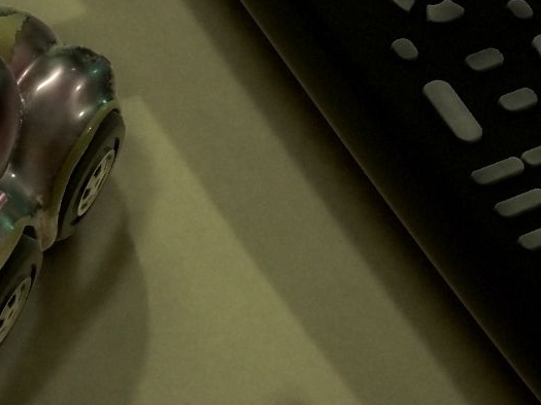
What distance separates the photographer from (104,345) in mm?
532

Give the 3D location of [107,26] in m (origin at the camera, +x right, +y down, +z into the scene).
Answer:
(-0.035, -0.038, 0.579)

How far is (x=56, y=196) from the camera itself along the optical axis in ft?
1.71

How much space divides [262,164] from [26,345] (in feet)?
0.23

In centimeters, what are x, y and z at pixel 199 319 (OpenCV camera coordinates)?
(-1.4, 2.3, 54.0)

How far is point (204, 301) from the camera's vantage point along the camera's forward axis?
21.36 inches

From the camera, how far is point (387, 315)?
0.55 m

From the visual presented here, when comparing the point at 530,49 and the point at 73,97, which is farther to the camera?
the point at 530,49

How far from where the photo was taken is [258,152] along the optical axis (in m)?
0.57

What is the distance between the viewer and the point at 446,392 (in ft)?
1.78

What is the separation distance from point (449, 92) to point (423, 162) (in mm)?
18

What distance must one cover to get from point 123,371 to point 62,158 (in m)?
0.04

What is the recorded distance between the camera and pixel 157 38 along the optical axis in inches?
22.83

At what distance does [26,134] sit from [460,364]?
100 mm

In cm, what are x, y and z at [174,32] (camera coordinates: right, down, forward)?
(-2.1, -3.6, 58.2)

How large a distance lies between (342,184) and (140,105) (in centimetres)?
4.5

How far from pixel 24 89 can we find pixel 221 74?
0.07m

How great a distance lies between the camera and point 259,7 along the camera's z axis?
0.57 m

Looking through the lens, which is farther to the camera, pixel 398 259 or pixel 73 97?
pixel 398 259

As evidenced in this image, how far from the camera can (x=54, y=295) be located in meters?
0.54
